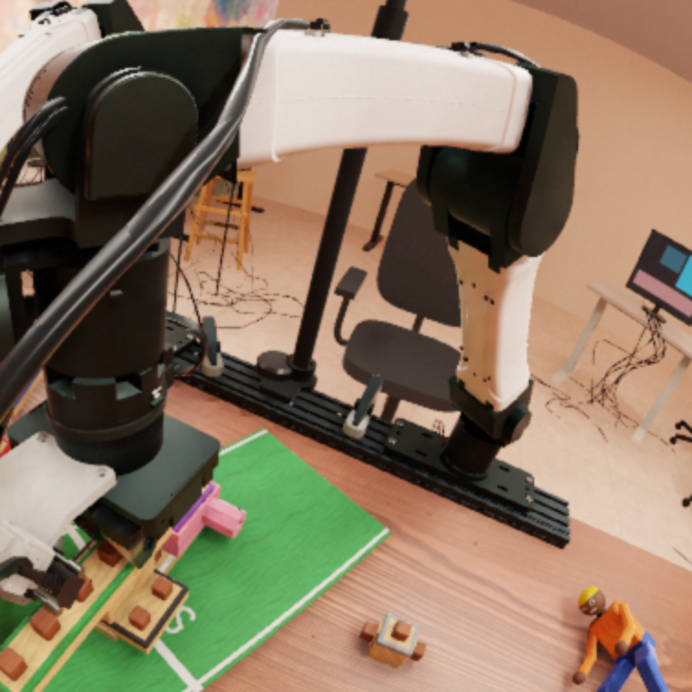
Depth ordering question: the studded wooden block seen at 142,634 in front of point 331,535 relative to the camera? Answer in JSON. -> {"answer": true}
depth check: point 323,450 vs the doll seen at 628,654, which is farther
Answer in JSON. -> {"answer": "point 323,450"}
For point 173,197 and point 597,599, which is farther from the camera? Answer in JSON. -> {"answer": "point 597,599"}
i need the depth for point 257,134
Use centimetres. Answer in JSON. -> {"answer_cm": 16.4}
